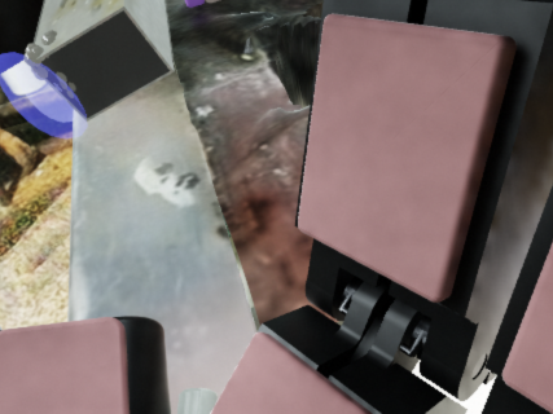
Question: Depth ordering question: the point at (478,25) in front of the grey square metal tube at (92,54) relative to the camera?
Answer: yes

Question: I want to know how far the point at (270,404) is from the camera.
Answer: 6.8 cm

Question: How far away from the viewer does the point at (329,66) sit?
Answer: 6.2 cm

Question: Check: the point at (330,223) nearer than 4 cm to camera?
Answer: no

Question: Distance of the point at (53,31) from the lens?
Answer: 9.1 cm

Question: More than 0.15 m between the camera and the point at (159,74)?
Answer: no

